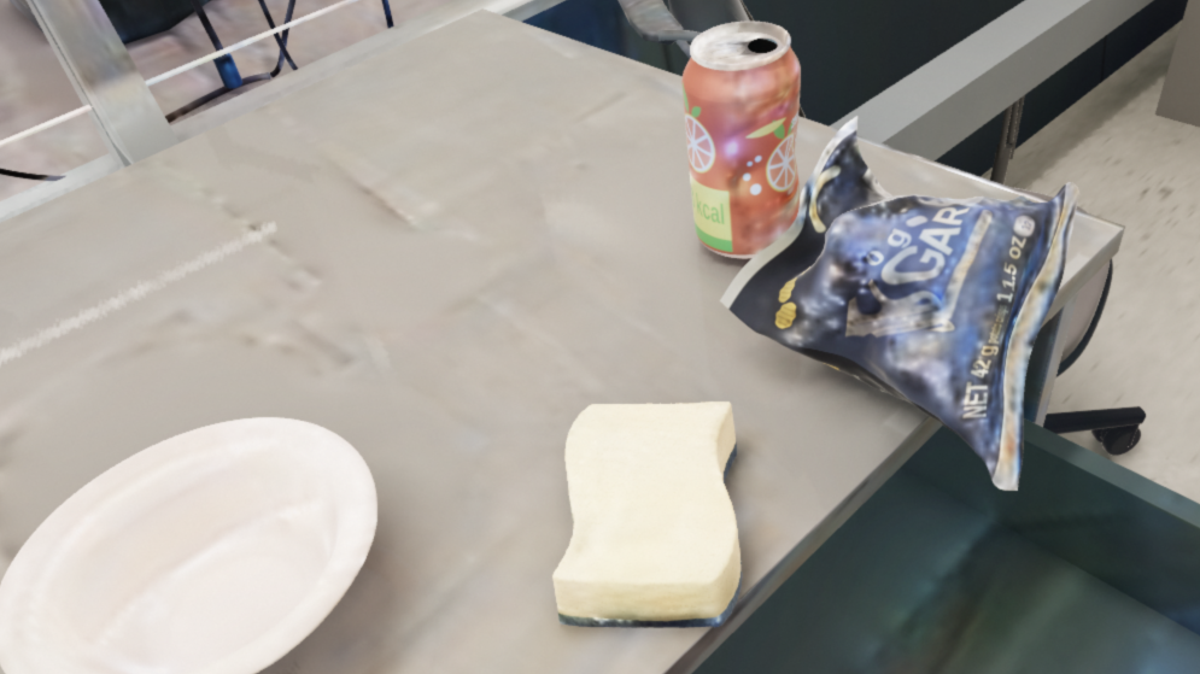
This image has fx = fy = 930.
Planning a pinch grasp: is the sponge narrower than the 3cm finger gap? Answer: no
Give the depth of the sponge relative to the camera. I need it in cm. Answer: 41.2
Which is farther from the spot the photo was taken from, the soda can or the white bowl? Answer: soda can
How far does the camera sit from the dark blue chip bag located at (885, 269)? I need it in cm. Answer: 41.7
